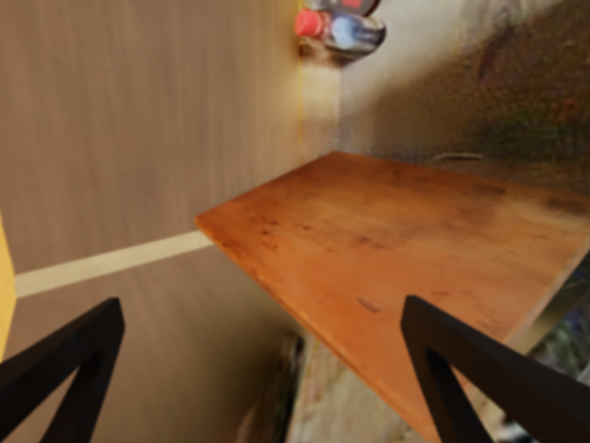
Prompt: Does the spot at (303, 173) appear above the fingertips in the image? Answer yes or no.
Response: Yes

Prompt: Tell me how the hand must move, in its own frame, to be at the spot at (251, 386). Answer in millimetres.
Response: Left by 5 millimeters, then down by 181 millimeters, then forward by 98 millimeters

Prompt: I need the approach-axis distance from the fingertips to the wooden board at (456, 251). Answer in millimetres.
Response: 181 millimeters

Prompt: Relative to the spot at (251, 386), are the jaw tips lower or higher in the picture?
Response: Higher

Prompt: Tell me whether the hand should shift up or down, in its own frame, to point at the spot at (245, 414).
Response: Down

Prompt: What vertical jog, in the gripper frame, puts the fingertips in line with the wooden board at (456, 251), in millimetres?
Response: Down by 103 millimeters

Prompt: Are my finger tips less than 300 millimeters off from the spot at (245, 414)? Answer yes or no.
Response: Yes

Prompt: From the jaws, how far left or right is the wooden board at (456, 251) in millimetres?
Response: Right by 199 millimeters

